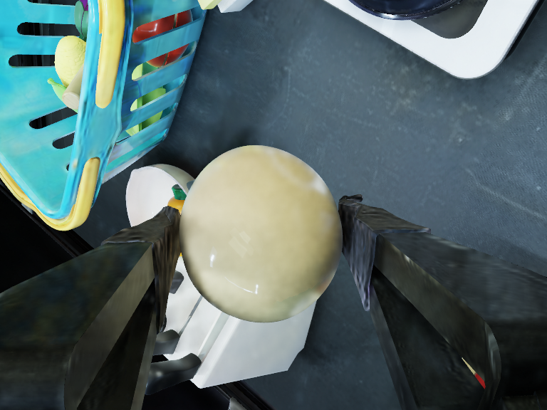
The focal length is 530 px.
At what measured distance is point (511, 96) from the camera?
0.977 feet

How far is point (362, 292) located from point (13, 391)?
0.289ft

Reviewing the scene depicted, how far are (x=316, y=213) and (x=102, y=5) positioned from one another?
23.8cm

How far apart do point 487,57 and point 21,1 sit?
38.2cm

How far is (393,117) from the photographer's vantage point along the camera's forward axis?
350 millimetres

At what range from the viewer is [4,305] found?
0.09 metres

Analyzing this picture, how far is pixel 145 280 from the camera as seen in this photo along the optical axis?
0.373 ft

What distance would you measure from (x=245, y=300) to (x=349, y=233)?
0.127 feet

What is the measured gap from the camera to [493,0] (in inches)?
10.07

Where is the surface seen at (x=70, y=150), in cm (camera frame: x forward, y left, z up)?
(49.2, 18.9, 5.1)

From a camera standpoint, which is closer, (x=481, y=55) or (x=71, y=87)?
(x=481, y=55)

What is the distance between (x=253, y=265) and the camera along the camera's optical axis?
0.382 feet

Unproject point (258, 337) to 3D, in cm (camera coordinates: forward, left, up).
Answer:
(39.2, 1.1, -9.8)

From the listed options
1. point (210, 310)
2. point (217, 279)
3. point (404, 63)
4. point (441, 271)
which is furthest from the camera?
point (210, 310)

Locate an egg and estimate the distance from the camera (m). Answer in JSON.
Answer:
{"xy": [250, 235], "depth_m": 0.118}

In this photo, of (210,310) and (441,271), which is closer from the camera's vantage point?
(441,271)

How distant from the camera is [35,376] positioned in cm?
7.0

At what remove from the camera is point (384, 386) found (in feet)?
1.44
